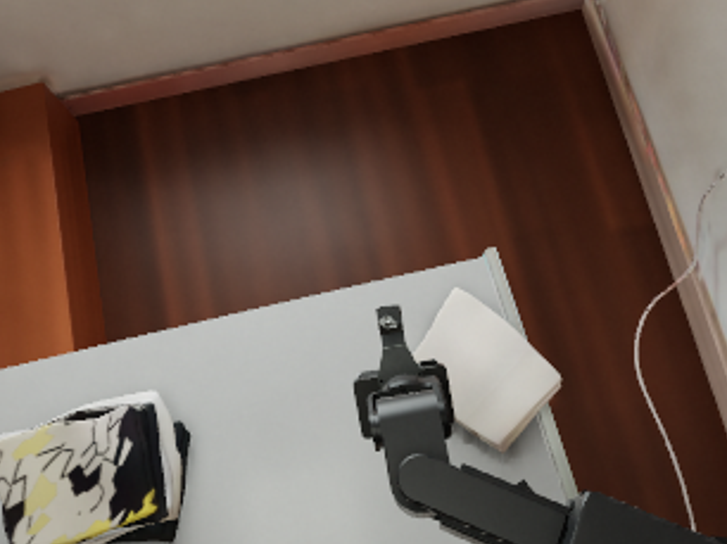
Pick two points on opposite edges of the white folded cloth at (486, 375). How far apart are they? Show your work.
True size ~ 18.7 cm
Opposite edges: (431, 327), (534, 417)
Size in the image = sqrt((534 - 431)**2 + (417 - 327)**2) = 137 px
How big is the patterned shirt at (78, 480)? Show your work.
True size ~ 18.8 cm
Opposite edges: (2, 502), (149, 460)
Size in the image = sqrt((149 - 2)**2 + (502 - 460)**2) = 153 px
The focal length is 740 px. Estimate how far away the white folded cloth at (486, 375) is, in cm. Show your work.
Distance from the camera = focal length * true size / size in the image = 740 * 18.7 / 137 = 101.0 cm
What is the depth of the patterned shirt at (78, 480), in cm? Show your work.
Distance from the camera = focal length * true size / size in the image = 740 * 18.8 / 153 = 90.9 cm
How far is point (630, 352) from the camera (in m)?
1.780
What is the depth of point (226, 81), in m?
1.993
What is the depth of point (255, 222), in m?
1.895
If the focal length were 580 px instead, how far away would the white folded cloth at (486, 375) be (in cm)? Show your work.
Distance from the camera = focal length * true size / size in the image = 580 * 18.7 / 137 = 79.2 cm
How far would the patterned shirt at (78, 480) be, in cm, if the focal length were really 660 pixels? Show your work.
Distance from the camera = focal length * true size / size in the image = 660 * 18.8 / 153 = 81.1 cm
